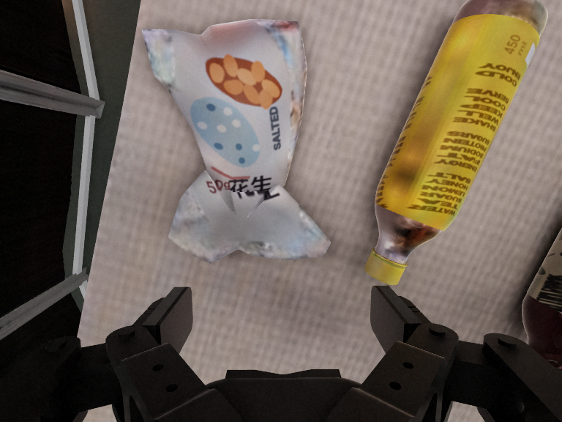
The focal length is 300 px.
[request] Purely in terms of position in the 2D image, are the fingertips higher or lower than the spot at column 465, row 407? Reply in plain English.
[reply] The fingertips are higher in the 2D image.
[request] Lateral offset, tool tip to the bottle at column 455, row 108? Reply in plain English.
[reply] My estimate is 11.1 centimetres right.
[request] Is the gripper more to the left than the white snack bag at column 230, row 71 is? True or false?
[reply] false
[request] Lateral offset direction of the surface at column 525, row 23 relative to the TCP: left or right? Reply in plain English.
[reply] Right for the surface at column 525, row 23.
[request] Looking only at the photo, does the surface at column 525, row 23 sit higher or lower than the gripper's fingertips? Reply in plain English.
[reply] The surface at column 525, row 23 is higher in the photo.
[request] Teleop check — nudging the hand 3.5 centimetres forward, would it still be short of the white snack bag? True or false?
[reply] true
